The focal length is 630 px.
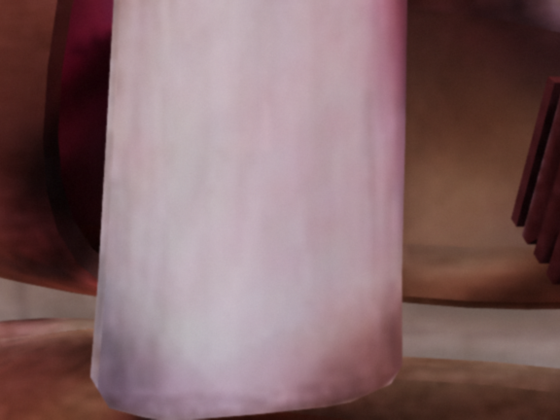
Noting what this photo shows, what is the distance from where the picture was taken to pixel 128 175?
7.6 cm

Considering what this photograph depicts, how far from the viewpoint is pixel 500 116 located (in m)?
0.144

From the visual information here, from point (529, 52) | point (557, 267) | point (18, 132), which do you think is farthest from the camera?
point (529, 52)

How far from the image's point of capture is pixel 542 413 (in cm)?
13.8

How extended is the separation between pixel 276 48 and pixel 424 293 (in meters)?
0.086

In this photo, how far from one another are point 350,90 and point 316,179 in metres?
0.012

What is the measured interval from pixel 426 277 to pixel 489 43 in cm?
5.6

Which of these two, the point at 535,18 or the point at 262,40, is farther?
the point at 535,18

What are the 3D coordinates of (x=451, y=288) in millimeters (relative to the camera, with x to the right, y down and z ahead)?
(39, 18, 143)

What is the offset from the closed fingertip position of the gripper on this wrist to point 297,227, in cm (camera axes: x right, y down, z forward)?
(0.7, 1.0, 0.2)

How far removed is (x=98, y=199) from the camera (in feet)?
0.573

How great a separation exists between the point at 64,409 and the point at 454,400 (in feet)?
0.285

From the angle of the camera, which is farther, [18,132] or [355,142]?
[18,132]

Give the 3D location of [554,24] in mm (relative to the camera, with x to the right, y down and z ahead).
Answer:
(61, -41, 140)

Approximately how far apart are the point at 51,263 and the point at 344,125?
8.3 cm

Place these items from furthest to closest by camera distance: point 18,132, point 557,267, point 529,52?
point 529,52 → point 18,132 → point 557,267

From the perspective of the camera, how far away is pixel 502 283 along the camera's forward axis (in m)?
0.140

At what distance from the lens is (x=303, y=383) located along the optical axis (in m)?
0.085

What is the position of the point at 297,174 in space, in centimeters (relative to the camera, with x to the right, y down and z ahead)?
(0.2, -0.4, 8.0)

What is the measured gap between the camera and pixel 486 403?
0.141 meters

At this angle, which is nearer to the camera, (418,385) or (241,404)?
(241,404)

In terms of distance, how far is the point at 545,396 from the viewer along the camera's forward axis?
0.448ft

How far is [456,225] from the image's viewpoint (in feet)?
0.481

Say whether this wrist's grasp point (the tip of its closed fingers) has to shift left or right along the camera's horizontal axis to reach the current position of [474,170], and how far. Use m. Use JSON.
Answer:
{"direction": "right", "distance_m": 0.050}

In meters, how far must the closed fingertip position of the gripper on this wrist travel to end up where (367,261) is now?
0.023

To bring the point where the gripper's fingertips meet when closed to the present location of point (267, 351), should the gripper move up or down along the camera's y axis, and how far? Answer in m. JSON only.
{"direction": "down", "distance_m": 0.027}
